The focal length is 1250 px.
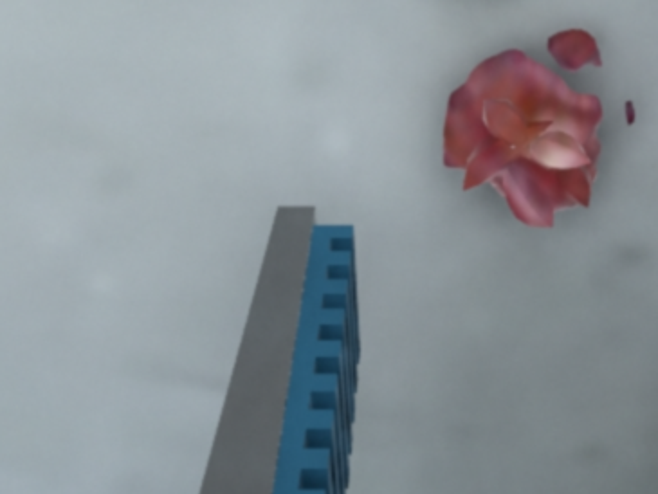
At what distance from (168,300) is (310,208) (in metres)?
0.056

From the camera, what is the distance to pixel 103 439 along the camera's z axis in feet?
0.620

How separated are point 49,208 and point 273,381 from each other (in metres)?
0.071

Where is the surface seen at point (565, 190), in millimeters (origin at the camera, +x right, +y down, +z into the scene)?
(28, -7, 146)

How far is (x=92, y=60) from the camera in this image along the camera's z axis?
150mm

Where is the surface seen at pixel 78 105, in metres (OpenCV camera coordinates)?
(-0.030, -0.017, 0.154)

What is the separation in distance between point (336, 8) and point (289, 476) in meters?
0.065

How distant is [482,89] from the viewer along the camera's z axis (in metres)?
0.143

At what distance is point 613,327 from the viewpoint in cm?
16.8

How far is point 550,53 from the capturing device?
0.141 m

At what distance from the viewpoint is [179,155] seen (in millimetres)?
157

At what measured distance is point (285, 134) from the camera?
15.4 cm

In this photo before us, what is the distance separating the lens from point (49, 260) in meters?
0.169

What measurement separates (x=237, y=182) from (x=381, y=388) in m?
0.039

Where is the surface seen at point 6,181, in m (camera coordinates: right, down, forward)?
(-0.040, -0.008, 0.162)

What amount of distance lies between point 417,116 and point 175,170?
0.103 feet

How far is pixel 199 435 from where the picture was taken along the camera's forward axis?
7.36 inches
